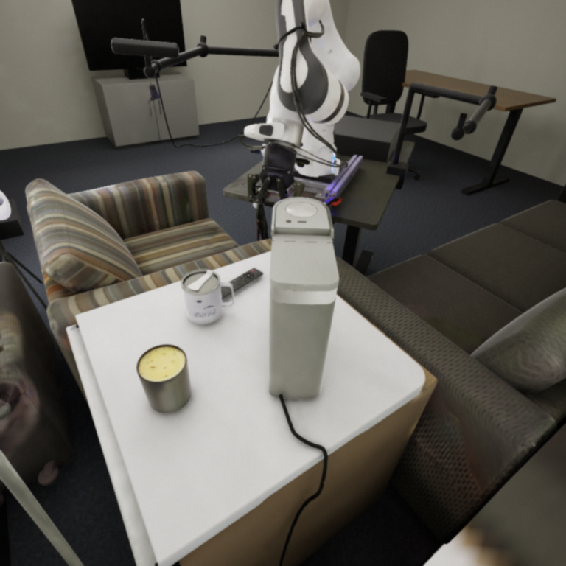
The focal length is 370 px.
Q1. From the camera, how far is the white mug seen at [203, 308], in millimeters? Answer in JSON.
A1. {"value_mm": 851}

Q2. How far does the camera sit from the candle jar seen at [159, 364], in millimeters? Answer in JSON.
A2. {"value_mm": 671}

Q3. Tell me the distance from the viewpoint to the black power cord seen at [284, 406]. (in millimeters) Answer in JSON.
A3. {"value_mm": 693}

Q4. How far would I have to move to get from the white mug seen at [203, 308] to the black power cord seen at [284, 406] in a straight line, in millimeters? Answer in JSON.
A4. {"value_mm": 301}

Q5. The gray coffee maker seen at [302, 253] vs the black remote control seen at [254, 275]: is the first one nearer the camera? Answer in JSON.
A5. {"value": true}

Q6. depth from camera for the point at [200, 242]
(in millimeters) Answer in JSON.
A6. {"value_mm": 1625}

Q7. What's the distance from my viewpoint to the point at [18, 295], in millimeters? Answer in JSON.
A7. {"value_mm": 1304}

